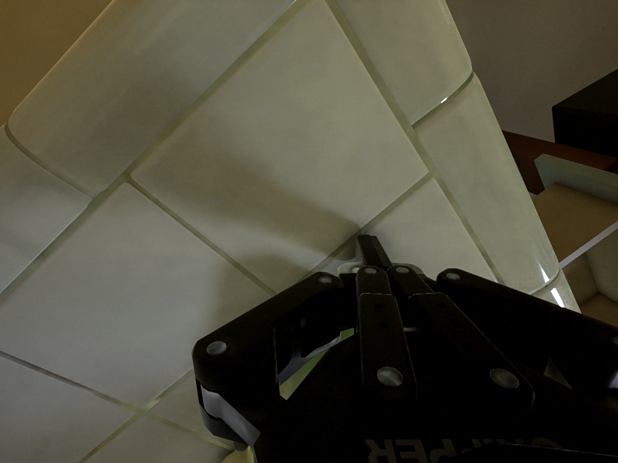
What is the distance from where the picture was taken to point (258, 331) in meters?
0.092

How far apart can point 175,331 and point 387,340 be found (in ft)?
0.429

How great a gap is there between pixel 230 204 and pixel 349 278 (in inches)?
2.49

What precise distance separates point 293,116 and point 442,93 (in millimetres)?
68

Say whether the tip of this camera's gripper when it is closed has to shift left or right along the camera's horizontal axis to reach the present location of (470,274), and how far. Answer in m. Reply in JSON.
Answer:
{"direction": "right", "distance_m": 0.031}

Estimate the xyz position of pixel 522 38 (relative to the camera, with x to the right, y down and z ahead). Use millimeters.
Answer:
(714, -645, 1077)

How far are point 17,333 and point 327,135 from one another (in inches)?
6.80

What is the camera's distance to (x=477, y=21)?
1022 mm

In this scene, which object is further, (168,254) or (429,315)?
(168,254)

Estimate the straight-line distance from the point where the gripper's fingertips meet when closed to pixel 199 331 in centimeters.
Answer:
10.0

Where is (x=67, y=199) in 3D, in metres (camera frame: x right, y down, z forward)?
(-0.098, -0.013, 0.131)

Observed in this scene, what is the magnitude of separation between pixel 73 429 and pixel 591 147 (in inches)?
34.34

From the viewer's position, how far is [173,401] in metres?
0.196

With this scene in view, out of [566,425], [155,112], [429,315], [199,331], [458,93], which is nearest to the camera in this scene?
[566,425]

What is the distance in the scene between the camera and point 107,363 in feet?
0.566

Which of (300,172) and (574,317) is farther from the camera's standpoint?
(300,172)

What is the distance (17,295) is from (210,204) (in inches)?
3.78

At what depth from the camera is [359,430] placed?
67 millimetres

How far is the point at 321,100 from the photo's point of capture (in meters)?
0.136

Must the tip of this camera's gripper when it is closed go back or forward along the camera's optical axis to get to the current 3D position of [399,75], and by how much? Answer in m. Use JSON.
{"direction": "back", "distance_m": 0.035}

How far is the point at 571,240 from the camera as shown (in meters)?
0.366

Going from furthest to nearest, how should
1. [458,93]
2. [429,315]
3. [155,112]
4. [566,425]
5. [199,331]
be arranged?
[199,331], [458,93], [155,112], [429,315], [566,425]

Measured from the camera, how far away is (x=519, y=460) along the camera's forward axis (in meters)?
0.036

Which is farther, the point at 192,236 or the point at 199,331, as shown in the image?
the point at 199,331

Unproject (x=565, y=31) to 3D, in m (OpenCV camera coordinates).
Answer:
(0.873, -0.680, 1.098)

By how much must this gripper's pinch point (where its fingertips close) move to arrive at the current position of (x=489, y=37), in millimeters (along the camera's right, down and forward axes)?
(559, -645, 880)

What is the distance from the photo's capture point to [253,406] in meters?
0.080
